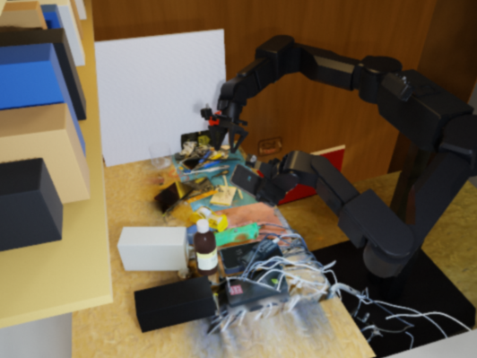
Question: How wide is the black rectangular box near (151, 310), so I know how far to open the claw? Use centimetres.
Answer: Just about 9.6 cm.

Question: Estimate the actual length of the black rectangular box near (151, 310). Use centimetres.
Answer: 16.9 cm, roughly.

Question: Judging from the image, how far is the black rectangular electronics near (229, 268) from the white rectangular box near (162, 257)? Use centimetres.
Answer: Roughly 17.0 cm in a straight line.

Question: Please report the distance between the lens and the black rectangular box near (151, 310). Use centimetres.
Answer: Maybe 89.5 cm.

